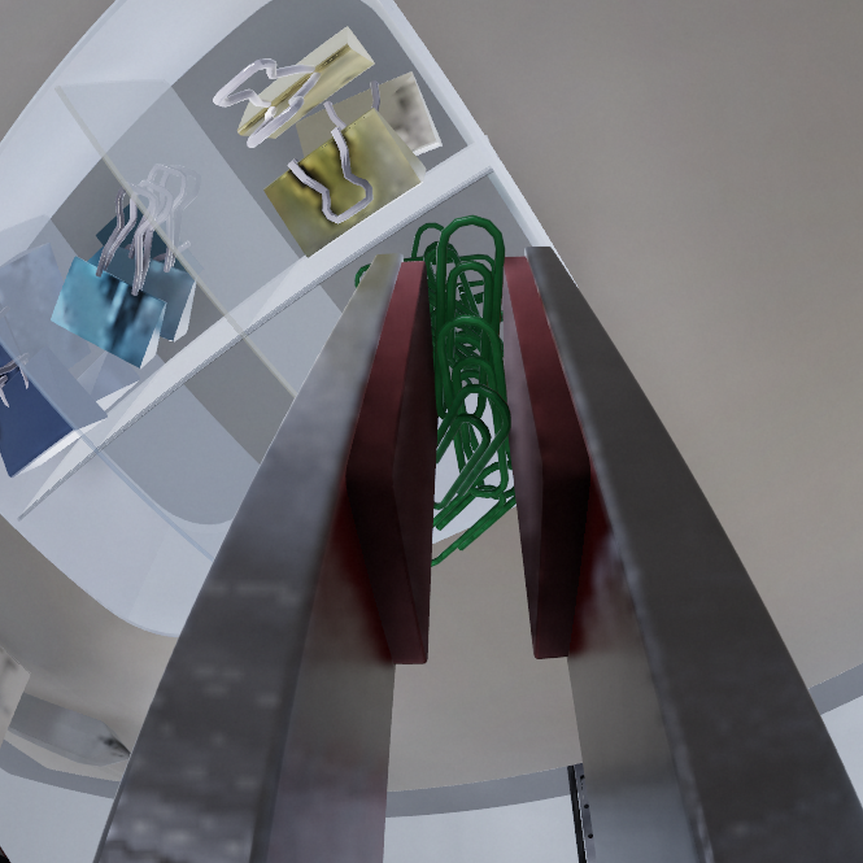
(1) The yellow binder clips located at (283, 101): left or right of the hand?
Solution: left
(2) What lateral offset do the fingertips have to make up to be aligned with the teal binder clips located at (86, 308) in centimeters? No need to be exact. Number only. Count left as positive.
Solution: +8
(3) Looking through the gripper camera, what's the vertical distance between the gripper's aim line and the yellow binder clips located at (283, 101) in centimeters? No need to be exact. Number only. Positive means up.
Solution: +3
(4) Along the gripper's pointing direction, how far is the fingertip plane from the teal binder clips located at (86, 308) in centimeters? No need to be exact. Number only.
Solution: 2
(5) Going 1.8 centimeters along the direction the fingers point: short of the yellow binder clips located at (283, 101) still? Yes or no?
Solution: Yes.
